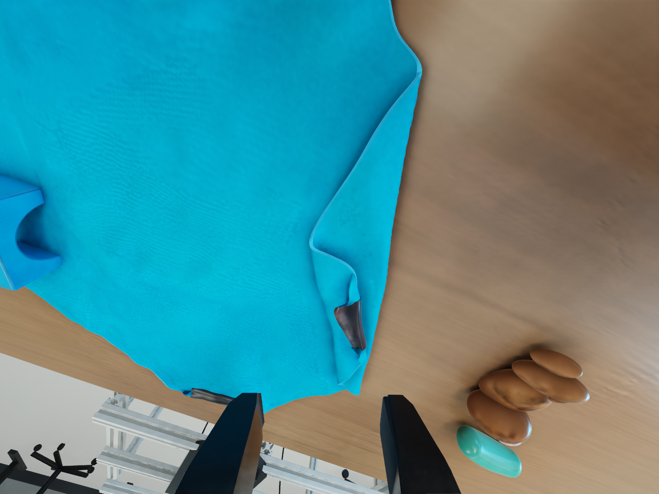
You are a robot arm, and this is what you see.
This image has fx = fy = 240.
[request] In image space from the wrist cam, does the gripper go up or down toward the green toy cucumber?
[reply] down
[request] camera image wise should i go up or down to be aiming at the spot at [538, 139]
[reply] up
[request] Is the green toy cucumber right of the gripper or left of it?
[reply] right
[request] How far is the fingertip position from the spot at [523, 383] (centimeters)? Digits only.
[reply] 15.1
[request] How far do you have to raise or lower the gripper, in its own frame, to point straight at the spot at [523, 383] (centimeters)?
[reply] down by 4.4
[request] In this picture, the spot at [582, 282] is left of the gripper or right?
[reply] right
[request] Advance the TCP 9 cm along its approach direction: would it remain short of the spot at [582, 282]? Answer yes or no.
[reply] No.
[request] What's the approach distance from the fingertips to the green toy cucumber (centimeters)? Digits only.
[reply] 4.8
